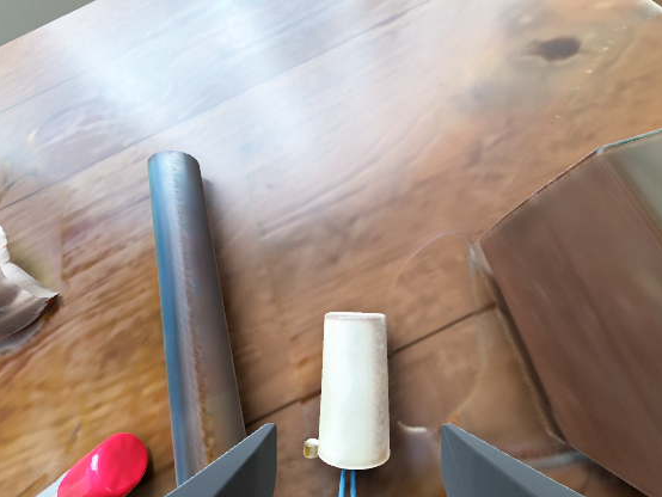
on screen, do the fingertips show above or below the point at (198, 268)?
Below
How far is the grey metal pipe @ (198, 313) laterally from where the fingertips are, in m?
Left 0.068 meters
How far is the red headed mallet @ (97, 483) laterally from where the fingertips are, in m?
Left 0.101 meters
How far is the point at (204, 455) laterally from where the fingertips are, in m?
Left 0.056 meters
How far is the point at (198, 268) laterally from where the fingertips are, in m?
Left 0.073 meters
